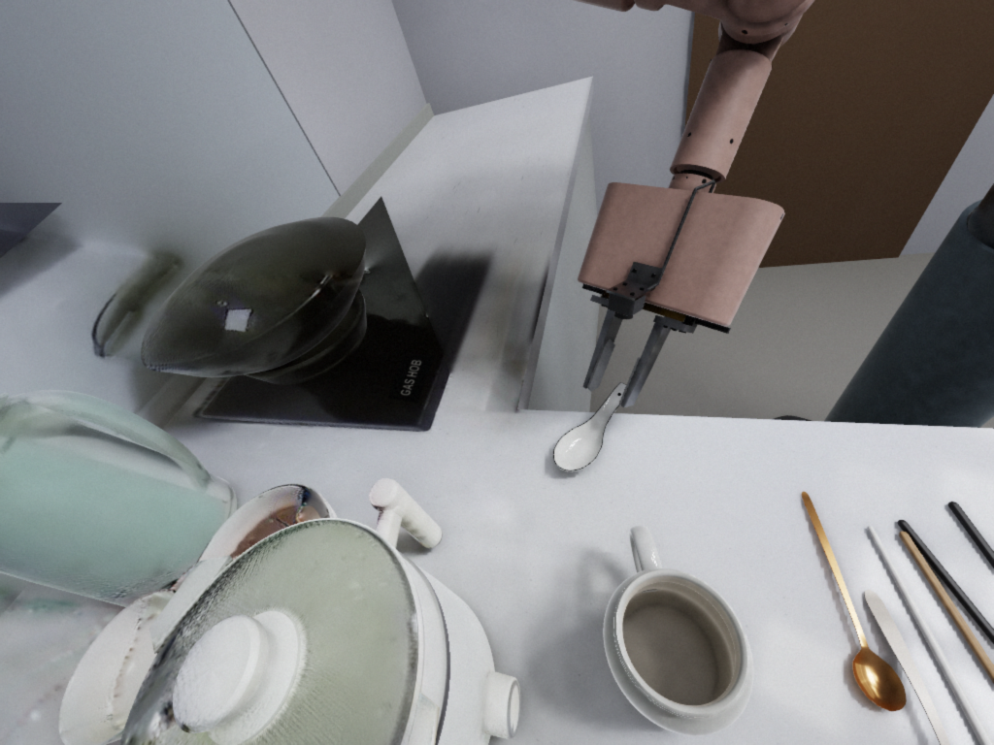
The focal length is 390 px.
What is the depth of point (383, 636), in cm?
19.0
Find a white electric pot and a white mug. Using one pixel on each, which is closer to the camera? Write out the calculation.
White electric pot: at (491, 712), depth: about 25.8 cm
White mug: at (660, 645), depth: about 28.9 cm
Depths: 25.8 < 28.9
Closer: white electric pot
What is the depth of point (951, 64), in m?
1.069
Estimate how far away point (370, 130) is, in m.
1.145
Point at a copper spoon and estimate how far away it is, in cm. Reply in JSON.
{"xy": [867, 663], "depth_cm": 25.9}
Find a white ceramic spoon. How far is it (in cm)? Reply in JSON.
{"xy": [576, 448], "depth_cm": 41.6}
